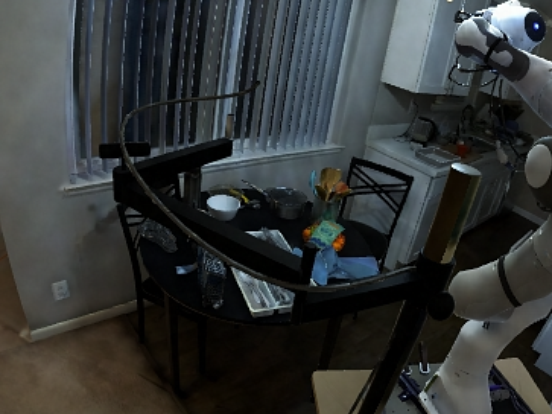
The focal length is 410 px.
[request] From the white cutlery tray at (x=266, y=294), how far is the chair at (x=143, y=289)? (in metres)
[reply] 0.73
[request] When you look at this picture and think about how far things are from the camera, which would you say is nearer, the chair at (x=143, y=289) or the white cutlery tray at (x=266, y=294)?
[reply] white cutlery tray
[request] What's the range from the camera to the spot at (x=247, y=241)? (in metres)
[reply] 0.38
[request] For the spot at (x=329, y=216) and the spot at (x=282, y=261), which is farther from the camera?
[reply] spot at (x=329, y=216)
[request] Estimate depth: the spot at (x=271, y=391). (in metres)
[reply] 1.93
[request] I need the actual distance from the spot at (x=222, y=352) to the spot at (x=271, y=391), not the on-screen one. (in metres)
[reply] 0.36
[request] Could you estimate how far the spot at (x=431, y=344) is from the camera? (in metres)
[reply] 2.34
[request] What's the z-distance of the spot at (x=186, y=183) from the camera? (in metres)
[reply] 1.89
